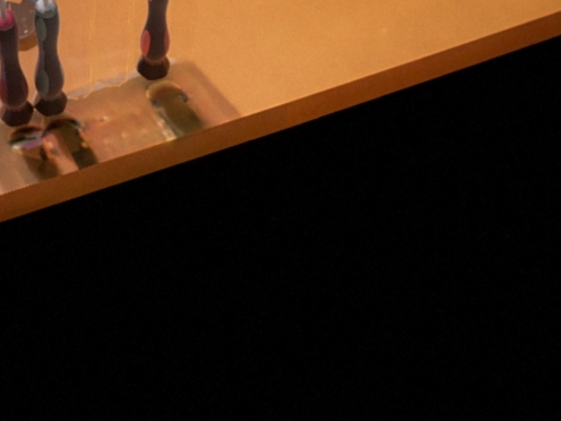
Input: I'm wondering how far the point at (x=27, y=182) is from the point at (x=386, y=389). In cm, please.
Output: Approximately 40 centimeters.
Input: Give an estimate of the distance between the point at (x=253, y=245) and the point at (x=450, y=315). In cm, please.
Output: Approximately 22 centimeters.
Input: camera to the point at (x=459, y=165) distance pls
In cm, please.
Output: Approximately 94 centimeters.
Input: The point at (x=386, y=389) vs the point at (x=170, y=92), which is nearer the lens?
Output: The point at (x=170, y=92).
